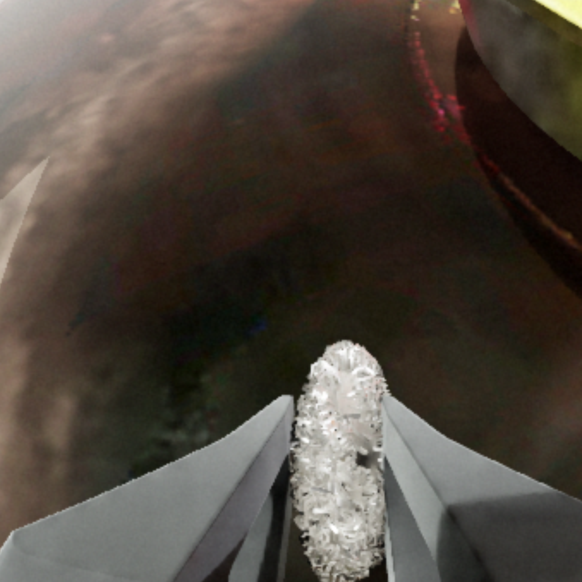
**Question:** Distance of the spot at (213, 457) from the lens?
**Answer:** around 0.062 metres

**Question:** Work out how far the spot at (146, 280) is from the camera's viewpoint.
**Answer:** around 0.199 metres

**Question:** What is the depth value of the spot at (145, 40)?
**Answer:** around 0.277 metres

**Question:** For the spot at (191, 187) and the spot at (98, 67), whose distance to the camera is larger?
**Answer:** the spot at (98, 67)

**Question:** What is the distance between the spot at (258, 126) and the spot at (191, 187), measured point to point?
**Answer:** around 0.046 metres

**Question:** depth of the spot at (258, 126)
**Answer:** around 0.220 metres

